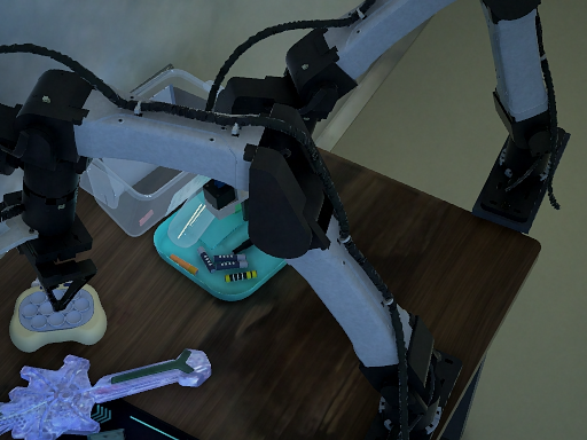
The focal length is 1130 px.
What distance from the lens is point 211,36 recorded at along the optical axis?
1.885 meters

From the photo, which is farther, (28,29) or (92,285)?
(92,285)

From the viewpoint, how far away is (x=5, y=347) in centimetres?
143.7

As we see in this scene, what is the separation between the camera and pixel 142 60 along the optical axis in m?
1.702

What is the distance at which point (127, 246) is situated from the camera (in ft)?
5.092

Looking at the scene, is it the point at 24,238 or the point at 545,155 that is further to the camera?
the point at 545,155

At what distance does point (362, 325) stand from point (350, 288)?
2.43 inches

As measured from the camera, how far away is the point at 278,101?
137.1cm

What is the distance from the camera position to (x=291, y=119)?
108.9 cm

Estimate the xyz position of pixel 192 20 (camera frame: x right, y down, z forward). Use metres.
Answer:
(-0.161, -0.318, 1.797)

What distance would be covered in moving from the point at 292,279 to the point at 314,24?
0.374 m

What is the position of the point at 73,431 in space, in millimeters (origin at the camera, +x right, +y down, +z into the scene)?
(-258, 249, 1331)

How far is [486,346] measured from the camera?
1.464 m

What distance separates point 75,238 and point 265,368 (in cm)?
33.5

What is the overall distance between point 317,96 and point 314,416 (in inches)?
15.35

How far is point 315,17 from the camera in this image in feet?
7.518

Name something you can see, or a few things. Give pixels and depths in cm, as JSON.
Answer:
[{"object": "clear rounded cylinder", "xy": [195, 212], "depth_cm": 153.0}]

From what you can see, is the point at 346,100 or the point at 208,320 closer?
the point at 208,320
